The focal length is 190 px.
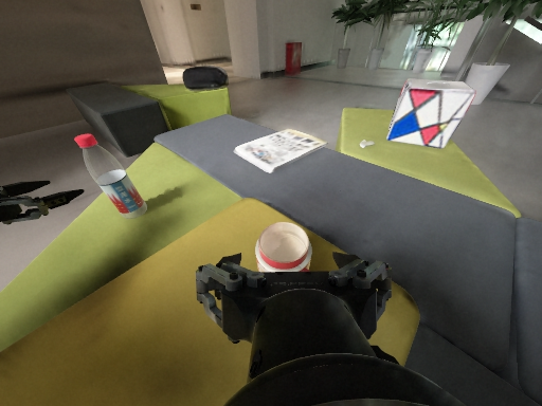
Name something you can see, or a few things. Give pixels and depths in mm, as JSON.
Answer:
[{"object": "clear water bottle", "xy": [121, 182], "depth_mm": 469}, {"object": "white patterned bag", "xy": [414, 111], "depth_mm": 742}, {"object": "white illustrated book", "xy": [271, 151], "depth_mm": 789}]

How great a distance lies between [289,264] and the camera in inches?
10.69

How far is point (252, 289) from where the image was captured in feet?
0.377

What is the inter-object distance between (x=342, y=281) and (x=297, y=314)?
5.5 cm

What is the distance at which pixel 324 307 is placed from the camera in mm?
75

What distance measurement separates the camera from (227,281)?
11.2cm

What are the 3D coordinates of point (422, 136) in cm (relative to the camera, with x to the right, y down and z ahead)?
(62.1, -27.0, 78.0)

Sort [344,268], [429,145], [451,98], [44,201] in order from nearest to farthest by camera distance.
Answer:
[344,268]
[44,201]
[451,98]
[429,145]

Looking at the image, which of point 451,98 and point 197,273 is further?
point 451,98

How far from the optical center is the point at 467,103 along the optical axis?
66.1 cm

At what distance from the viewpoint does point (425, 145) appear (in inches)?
31.27

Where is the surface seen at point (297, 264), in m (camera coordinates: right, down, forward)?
(0.040, 0.091, 0.280)

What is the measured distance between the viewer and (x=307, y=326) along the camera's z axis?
0.209ft

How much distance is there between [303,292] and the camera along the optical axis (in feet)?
0.281

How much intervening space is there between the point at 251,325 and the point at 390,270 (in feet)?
0.360

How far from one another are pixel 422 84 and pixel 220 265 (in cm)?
100.9

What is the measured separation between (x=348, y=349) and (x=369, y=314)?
0.205 feet

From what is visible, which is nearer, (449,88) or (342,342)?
(342,342)
